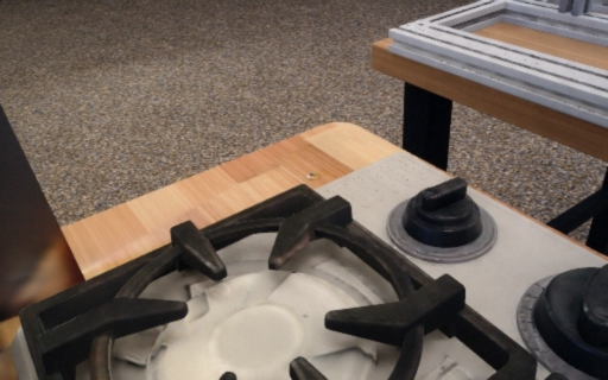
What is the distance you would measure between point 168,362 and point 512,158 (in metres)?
1.251

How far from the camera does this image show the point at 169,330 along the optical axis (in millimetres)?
200

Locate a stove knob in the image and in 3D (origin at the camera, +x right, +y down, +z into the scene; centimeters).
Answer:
(443, 207), at (6.1, 0.8, 23.5)

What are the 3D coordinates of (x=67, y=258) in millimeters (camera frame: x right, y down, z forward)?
(-106, 31, 240)

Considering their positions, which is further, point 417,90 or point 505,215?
point 417,90

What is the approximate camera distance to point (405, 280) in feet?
0.642

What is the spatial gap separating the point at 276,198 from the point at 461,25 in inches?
13.02

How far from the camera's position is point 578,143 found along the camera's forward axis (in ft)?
1.185

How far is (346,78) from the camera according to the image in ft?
5.868

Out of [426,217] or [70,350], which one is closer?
[70,350]

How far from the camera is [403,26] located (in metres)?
0.471

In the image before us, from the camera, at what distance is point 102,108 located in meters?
1.738

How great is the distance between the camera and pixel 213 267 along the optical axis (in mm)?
204

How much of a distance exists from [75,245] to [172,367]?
0.399 feet

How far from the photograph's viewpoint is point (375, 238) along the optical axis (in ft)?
0.743

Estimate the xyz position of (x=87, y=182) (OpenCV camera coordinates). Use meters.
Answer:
(-0.551, -0.020, 1.360)

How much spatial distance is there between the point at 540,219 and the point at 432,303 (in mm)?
1022

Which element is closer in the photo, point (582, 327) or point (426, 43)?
point (582, 327)
